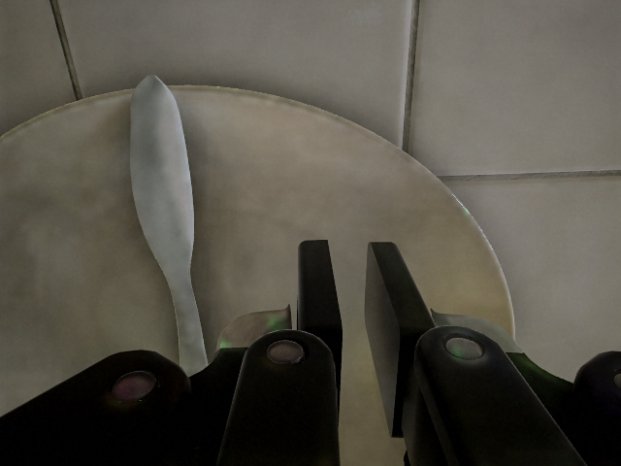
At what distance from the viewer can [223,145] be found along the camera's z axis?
0.419ft

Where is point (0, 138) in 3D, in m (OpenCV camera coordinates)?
(-0.084, -0.026, 0.114)

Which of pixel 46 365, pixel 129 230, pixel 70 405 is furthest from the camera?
pixel 46 365

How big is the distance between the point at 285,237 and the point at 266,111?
54 millimetres

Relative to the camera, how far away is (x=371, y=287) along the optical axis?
92 millimetres

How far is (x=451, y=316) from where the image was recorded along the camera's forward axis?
0.230 feet

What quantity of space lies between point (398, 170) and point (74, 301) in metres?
0.14

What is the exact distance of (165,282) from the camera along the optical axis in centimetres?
16.4

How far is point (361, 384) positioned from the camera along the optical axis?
7.41 inches

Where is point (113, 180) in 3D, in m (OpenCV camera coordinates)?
(-0.064, -0.017, 0.136)

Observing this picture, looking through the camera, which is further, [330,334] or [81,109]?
[81,109]

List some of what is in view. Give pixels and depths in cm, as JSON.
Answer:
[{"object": "white utensil", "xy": [150, 145], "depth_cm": 11.6}]

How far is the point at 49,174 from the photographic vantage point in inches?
5.04

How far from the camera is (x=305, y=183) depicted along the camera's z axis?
0.454 ft

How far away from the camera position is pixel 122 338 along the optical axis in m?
0.18

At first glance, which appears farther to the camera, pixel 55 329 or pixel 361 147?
pixel 55 329

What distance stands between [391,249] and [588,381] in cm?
4.6

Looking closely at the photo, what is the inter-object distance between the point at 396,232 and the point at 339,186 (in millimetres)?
27
